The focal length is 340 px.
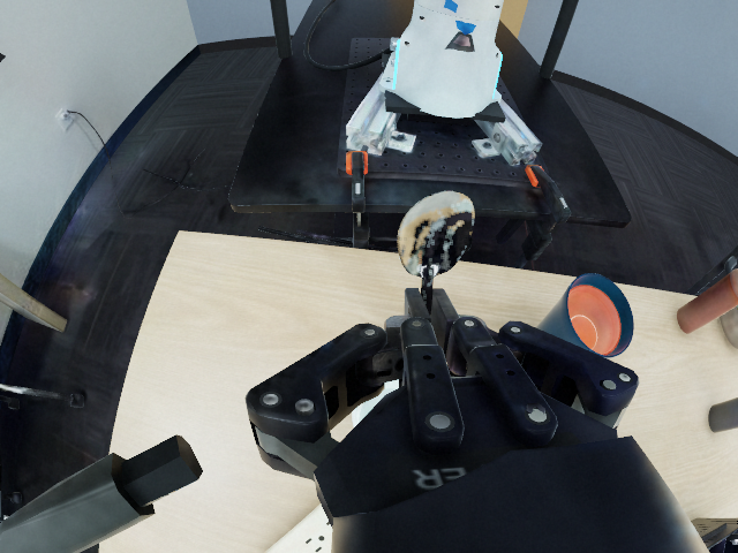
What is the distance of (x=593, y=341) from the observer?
0.974 feet

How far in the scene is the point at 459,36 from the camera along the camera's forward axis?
316mm

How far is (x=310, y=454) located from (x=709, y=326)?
27.42 inches

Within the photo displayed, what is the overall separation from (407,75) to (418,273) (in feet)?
1.158

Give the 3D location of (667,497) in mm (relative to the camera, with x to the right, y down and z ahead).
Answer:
(44, 33, 28)

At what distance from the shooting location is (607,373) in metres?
0.090

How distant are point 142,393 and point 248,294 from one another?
0.604ft

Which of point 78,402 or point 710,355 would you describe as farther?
point 78,402

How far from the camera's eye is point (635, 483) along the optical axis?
0.031m

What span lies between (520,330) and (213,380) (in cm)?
33.2

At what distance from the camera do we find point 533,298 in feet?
1.313

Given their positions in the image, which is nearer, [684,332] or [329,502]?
[329,502]

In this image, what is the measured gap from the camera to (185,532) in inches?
9.90

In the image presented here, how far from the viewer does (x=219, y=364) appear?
0.348 m

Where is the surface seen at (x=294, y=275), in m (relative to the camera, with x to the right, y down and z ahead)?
(-0.091, -0.001, 0.406)

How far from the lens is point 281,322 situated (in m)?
0.377

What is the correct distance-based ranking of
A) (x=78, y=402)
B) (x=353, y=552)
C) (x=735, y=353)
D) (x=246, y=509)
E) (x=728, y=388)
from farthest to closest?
(x=78, y=402) → (x=735, y=353) → (x=728, y=388) → (x=246, y=509) → (x=353, y=552)
